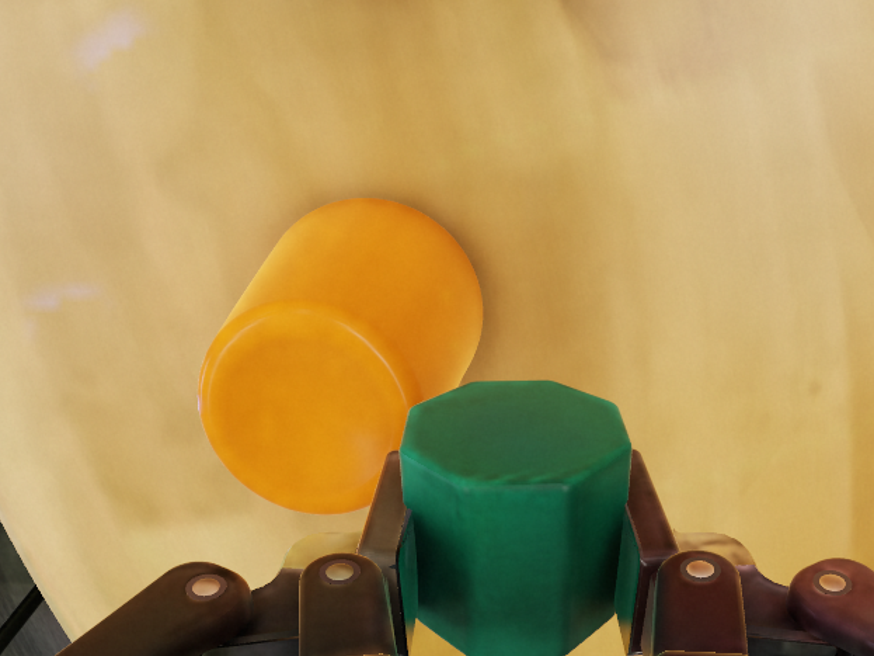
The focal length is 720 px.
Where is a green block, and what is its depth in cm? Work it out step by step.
Position in the image: (484, 448)
Edges: (414, 522), (622, 517)
Size in the image = √((622 − 414)² + (522 − 517)²) = 208 px
True size ≈ 3.4 cm
Distance = focal length × true size ÷ size in the image = 720 × 3.4 ÷ 208 = 11.8 cm
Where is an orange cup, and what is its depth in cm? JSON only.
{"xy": [291, 426], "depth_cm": 16.3}
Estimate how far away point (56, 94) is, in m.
0.223
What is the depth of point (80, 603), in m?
0.287
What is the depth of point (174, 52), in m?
0.220
